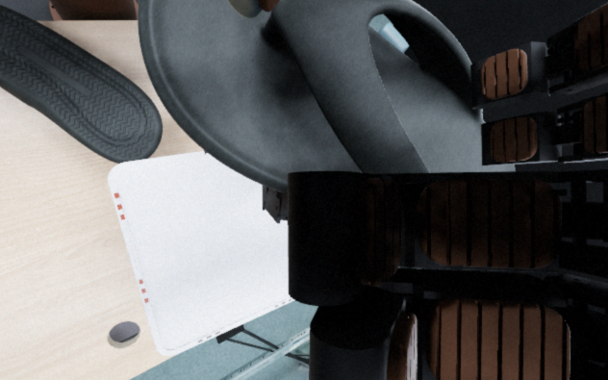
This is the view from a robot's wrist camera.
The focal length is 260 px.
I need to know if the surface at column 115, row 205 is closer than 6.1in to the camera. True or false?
False
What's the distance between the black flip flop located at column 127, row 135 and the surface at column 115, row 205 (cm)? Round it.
13
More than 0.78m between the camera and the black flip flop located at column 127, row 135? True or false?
False
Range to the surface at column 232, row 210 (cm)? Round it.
37
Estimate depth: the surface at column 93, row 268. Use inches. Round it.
17
